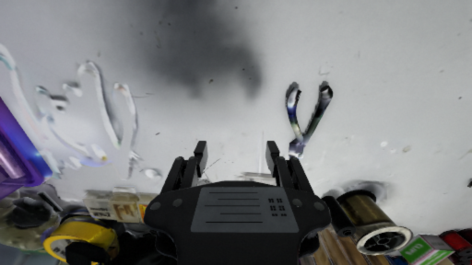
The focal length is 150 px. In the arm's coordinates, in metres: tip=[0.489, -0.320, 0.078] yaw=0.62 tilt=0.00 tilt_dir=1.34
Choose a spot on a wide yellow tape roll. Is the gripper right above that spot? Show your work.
Wide yellow tape roll: pixel (55, 247)
Spot straight below the gripper: (236, 121)
Error right in the picture ≈ -0.312 m
Error up in the picture ≈ -0.216 m
Picture right, in the arm's axes = (cos(yaw), sin(yaw)) = (cos(0.62), sin(0.62)) = (0.814, 0.581)
Picture up, in the arm's axes = (-sin(yaw), cos(yaw)) = (-0.581, 0.814)
Move = error right × picture right + error up × picture up = -0.312 × (0.814, 0.581) + (-0.216) × (-0.581, 0.814) = (-0.128, -0.357) m
New position = tip + move = (0.489, -0.320) + (-0.128, -0.357) = (0.361, -0.677) m
Distance to move = √((-0.128)² + (-0.357)²) = 0.379 m
Lined up (within 0.02 m)? 0.379 ≥ 0.02, so no
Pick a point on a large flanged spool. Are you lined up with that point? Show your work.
Large flanged spool: pixel (372, 224)
Spot straight below the gripper: (236, 121)
Error right in the picture ≈ 0.202 m
Error up in the picture ≈ -0.143 m
Picture right, in the arm's axes = (cos(yaw), sin(yaw)) = (cos(0.62), sin(0.62)) = (0.814, 0.581)
Picture up, in the arm's axes = (-sin(yaw), cos(yaw)) = (-0.581, 0.814)
Move = error right × picture right + error up × picture up = 0.202 × (0.814, 0.581) + (-0.143) × (-0.581, 0.814) = (0.248, 0.001) m
New position = tip + move = (0.489, -0.320) + (0.248, 0.001) = (0.737, -0.319) m
Distance to move = √(0.248² + 0.001²) = 0.248 m
Lined up (within 0.02 m)? 0.248 ≥ 0.02, so no
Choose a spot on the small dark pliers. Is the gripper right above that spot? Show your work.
Small dark pliers: pixel (324, 99)
Spot straight below the gripper: (236, 121)
Error right in the picture ≈ 0.106 m
Error up in the picture ≈ 0.033 m
Picture right, in the arm's axes = (cos(yaw), sin(yaw)) = (cos(0.62), sin(0.62)) = (0.814, 0.581)
Picture up, in the arm's axes = (-sin(yaw), cos(yaw)) = (-0.581, 0.814)
Move = error right × picture right + error up × picture up = 0.106 × (0.814, 0.581) + 0.033 × (-0.581, 0.814) = (0.067, 0.088) m
New position = tip + move = (0.489, -0.320) + (0.067, 0.088) = (0.556, -0.232) m
Distance to move = √(0.067² + 0.088²) = 0.111 m
Lined up (within 0.02 m)? 0.111 ≥ 0.02, so no
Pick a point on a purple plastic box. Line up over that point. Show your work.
Purple plastic box: pixel (10, 133)
Spot straight below the gripper: (236, 121)
Error right in the picture ≈ -0.298 m
Error up in the picture ≈ -0.013 m
Picture right, in the arm's axes = (cos(yaw), sin(yaw)) = (cos(0.62), sin(0.62)) = (0.814, 0.581)
Picture up, in the arm's axes = (-sin(yaw), cos(yaw)) = (-0.581, 0.814)
Move = error right × picture right + error up × picture up = -0.298 × (0.814, 0.581) + (-0.013) × (-0.581, 0.814) = (-0.235, -0.184) m
New position = tip + move = (0.489, -0.320) + (-0.235, -0.184) = (0.254, -0.504) m
Distance to move = √((-0.235)² + (-0.184)²) = 0.298 m
Already lined up (within 0.02 m)? 0.298 ≥ 0.02, so no
